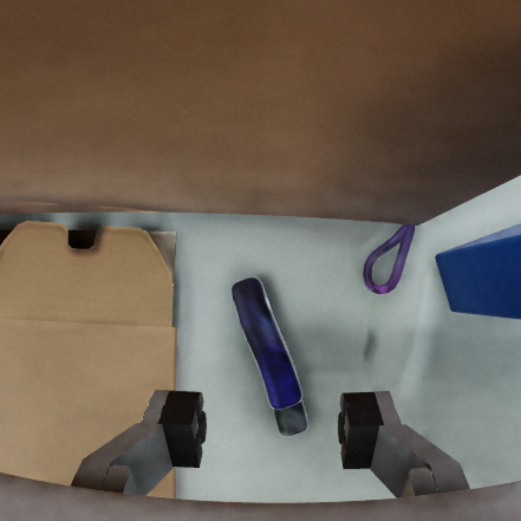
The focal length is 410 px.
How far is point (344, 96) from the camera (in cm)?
7.5
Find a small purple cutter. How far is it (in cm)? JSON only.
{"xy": [286, 398], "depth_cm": 20.4}
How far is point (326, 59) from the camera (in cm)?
6.1
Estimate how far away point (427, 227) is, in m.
0.21
